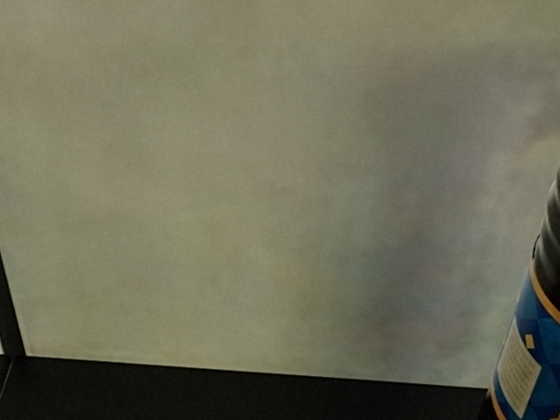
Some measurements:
Operator: I'd like the distance from the camera to the point at (536, 214). In cm, please.
Robot: 34.2 cm
Operator: what is distance of the point at (114, 135) to the camera
In cm, please.
Robot: 32.9 cm
Operator: Quick sanity check: the point at (124, 132) more than 70 cm out from the camera?
Robot: no
Operator: Please report the distance between the lens and the point at (227, 184). In cm, please.
Robot: 34.1 cm
